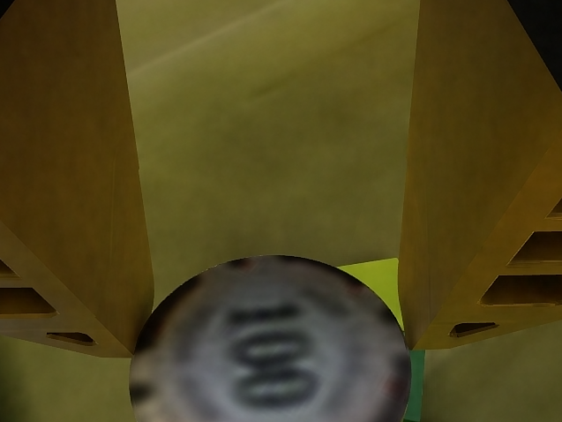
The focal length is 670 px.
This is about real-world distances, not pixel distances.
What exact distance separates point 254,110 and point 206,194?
4.6 centimetres

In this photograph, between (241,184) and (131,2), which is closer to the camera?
(241,184)

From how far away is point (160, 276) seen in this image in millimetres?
210

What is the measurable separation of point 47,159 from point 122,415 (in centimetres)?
12.9

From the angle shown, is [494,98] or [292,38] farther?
[292,38]

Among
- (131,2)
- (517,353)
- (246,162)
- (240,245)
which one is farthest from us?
(131,2)

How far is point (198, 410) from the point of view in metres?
0.090

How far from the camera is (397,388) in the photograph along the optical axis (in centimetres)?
9.2

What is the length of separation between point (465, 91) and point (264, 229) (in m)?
0.154

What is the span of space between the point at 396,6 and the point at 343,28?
31 millimetres

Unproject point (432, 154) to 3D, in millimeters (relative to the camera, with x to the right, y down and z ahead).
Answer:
(19, -7, 85)

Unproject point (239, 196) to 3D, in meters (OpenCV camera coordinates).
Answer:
(-0.014, -0.005, 0.232)

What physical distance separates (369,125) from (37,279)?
7.76 inches

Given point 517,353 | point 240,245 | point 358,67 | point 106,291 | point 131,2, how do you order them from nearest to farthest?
1. point 106,291
2. point 517,353
3. point 240,245
4. point 358,67
5. point 131,2

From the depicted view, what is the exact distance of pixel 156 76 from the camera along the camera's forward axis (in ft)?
0.902

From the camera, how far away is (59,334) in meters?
0.090

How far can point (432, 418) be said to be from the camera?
0.590 ft

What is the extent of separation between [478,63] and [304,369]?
49mm

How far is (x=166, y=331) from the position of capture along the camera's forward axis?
0.099 m

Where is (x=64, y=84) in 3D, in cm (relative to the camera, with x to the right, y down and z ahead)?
(-2.4, -1.4, 7.5)

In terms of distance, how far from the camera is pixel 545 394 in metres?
0.184

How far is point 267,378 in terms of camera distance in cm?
9.3

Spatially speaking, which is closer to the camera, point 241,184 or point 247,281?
point 247,281
